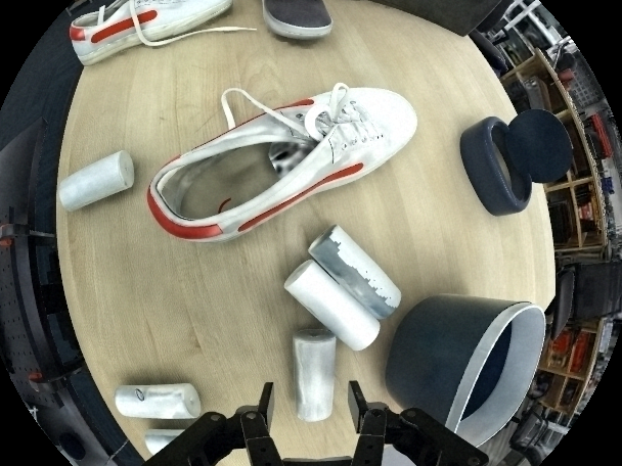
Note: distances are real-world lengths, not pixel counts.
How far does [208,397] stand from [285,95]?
29.5 cm

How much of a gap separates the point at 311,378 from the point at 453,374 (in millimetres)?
102

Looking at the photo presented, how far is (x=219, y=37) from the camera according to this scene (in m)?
0.186

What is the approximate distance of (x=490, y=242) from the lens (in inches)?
9.34

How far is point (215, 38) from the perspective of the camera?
185 millimetres

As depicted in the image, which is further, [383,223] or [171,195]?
[383,223]

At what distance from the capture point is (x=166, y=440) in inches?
4.47

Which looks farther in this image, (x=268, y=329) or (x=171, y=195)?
(x=268, y=329)

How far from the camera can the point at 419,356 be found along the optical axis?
147 mm

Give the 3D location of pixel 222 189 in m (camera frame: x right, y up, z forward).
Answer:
(-0.066, 0.032, 0.158)

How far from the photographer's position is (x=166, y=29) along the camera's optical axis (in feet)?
0.511

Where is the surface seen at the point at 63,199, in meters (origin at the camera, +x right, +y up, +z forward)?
(-0.220, 0.030, 0.114)

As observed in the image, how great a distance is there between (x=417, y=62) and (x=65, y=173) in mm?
481

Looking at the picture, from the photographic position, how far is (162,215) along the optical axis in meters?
0.095

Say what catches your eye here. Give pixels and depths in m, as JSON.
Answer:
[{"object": "roll", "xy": [311, 409], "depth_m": 0.142}, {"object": "dark blue round container", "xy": [491, 372], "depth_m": 0.165}, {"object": "white red shoe", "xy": [209, 184], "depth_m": 0.156}, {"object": "dark blue lidded ring", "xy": [521, 145], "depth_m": 0.214}]

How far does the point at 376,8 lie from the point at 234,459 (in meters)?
0.686

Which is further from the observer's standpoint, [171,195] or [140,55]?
[140,55]

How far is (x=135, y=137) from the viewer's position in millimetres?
159
